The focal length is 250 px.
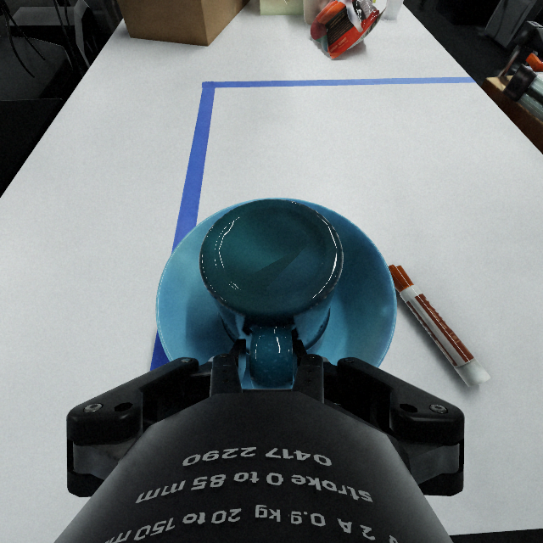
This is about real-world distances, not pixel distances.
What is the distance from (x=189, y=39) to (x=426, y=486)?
78.7 centimetres

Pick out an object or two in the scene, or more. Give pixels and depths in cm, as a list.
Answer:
- red snack bag (335,20): 51.1 cm
- dark green mug (288,277): 15.2 cm
- red brown marker (461,355): 20.8 cm

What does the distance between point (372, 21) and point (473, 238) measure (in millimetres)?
495

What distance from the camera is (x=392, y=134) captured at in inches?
15.44

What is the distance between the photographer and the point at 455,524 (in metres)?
0.170

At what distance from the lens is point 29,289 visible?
0.845 ft

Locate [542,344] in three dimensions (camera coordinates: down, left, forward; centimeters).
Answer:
(6.8, -25.1, 23.0)

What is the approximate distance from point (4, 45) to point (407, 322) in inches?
71.34

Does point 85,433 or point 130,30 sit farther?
point 130,30

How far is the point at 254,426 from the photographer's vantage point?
4.0 centimetres

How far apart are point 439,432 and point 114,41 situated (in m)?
0.861

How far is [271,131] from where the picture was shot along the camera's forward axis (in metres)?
0.397

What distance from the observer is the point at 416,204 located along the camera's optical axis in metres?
0.317

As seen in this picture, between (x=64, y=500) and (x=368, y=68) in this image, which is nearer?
(x=64, y=500)

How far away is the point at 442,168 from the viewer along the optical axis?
35.2 cm

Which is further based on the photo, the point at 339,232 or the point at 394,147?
the point at 394,147

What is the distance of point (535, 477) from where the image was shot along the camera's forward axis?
0.598 ft

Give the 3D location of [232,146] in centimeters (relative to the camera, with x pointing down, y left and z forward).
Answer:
(-19.0, 5.9, 37.7)
